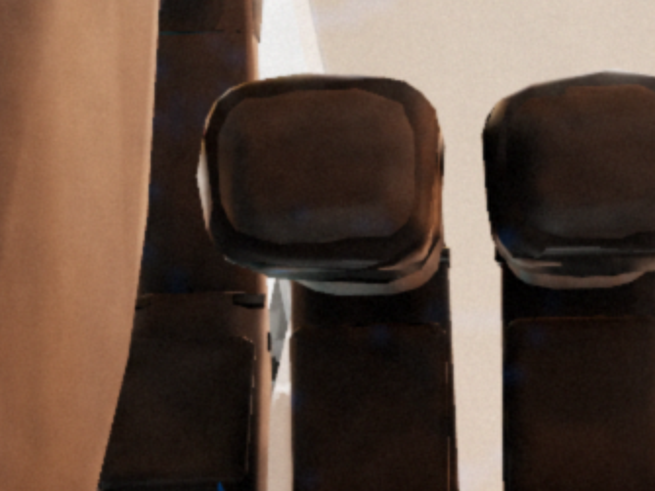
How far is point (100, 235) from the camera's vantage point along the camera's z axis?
0.218ft

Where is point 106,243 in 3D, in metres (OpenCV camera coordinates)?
(-0.011, 0.000, 0.068)

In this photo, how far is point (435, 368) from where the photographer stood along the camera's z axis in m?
0.13

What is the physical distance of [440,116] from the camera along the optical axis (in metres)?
0.32

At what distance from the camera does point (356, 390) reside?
0.441ft

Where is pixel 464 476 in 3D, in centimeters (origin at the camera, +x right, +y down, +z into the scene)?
(2.8, 4.7, 27.6)

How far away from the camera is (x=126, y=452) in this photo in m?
0.14

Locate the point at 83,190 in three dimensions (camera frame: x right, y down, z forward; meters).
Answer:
(-0.011, -0.002, 0.063)

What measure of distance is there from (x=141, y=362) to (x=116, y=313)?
3.28 inches

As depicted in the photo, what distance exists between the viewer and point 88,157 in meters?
0.06

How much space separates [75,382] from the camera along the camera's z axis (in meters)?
0.06

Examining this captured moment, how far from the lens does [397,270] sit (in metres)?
0.10

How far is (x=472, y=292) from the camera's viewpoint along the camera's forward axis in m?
0.30
